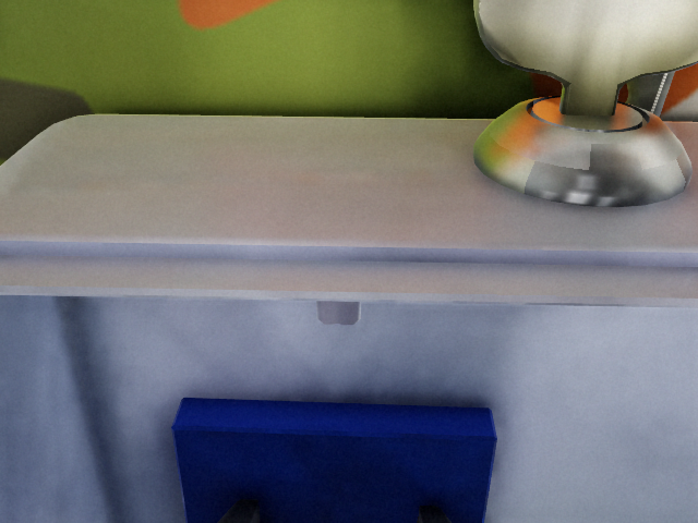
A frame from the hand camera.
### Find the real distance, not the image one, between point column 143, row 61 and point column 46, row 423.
about 5 centimeters

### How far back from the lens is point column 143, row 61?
about 8 centimeters

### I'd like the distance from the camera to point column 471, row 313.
about 9 centimeters

